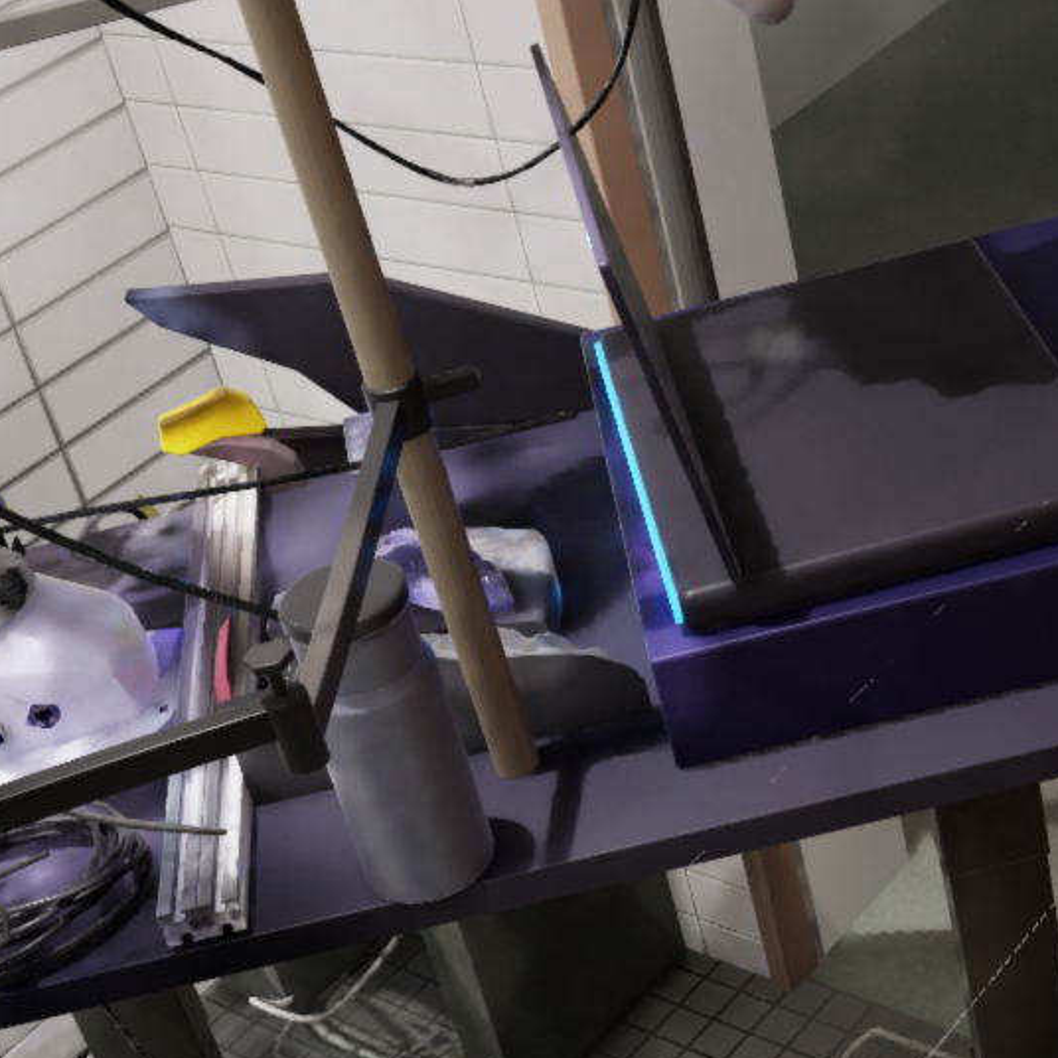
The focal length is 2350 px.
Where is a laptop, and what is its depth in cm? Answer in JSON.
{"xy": [960, 393], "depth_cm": 159.3}
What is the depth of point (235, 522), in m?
1.863
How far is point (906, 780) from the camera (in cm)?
145.9
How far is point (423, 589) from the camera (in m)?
1.671
